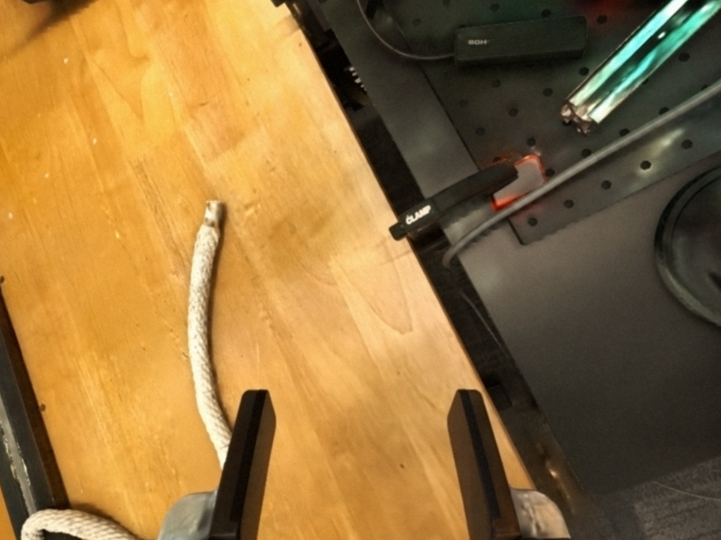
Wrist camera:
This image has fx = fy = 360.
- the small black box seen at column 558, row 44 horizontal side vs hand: Right
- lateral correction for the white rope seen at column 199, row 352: Left
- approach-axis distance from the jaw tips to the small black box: 21.8 cm
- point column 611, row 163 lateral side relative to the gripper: Right
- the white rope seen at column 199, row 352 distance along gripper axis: 13.7 cm
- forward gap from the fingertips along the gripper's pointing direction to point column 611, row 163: 16.7 cm
